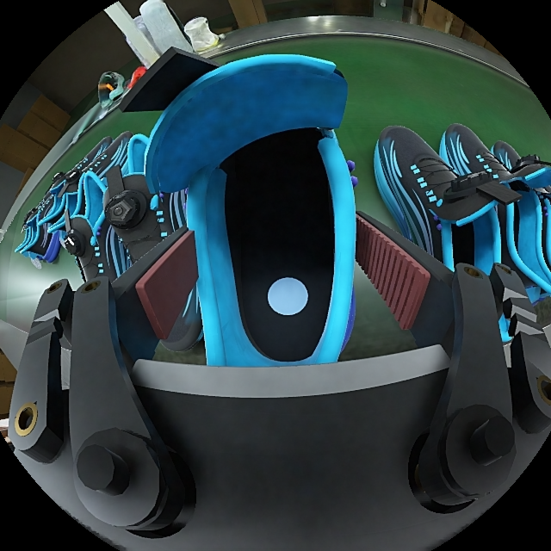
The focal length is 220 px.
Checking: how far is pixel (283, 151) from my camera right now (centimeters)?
approximately 16.1 centimeters
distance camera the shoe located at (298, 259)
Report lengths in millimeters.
approximately 151 millimeters
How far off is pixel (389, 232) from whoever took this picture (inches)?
approximately 3.1 inches
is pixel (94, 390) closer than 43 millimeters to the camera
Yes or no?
yes
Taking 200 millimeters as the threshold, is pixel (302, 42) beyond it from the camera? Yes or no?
yes
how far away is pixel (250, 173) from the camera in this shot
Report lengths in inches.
approximately 6.5 inches
